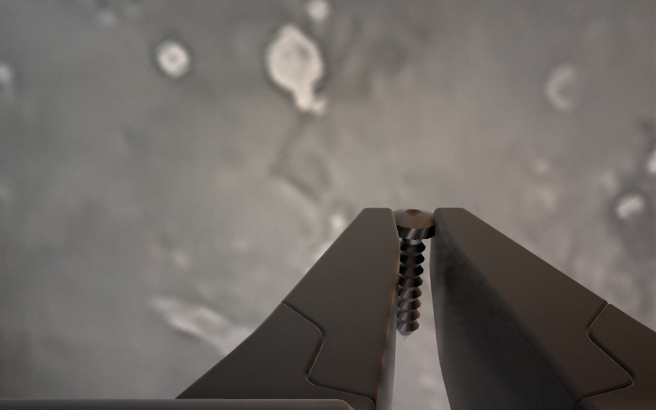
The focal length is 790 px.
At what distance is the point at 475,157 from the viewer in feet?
0.697

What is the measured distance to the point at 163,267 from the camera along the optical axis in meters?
0.223

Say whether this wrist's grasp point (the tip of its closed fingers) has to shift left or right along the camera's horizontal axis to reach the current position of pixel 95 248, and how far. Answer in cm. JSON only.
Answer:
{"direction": "left", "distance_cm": 7.6}

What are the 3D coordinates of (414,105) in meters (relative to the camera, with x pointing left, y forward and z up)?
(-0.023, 0.208, 0.026)

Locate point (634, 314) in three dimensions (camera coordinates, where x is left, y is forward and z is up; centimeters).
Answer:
(-8.7, 22.6, -3.1)

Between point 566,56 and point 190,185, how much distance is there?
105 mm

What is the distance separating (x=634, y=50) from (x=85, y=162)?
0.148 m

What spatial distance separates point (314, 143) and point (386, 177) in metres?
0.022

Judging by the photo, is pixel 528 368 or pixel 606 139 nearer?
pixel 528 368

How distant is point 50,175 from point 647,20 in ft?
0.532

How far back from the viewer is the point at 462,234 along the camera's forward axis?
0.096 m

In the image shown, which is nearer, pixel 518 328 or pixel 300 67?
pixel 518 328

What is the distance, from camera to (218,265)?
0.729 ft

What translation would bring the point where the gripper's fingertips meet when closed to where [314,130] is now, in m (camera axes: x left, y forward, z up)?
(0.014, 0.099, 0.025)

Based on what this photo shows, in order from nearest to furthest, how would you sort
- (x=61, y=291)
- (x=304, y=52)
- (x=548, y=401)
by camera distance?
1. (x=548, y=401)
2. (x=304, y=52)
3. (x=61, y=291)

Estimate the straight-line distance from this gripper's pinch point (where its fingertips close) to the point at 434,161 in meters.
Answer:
0.104

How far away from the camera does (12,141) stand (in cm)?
21.2

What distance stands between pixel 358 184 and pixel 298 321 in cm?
14.4

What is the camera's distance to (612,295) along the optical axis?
22.4 centimetres

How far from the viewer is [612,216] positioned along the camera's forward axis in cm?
21.7

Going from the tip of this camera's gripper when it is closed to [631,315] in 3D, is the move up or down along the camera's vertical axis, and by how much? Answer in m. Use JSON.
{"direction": "down", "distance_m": 0.026}

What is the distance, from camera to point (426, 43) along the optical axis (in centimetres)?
20.4

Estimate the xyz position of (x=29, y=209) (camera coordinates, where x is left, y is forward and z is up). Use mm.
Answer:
(82, 218, -1)

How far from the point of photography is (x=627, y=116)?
20.9 cm

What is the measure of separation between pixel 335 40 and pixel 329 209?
46 mm

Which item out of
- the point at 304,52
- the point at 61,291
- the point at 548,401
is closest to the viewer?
the point at 548,401

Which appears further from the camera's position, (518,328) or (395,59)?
(395,59)
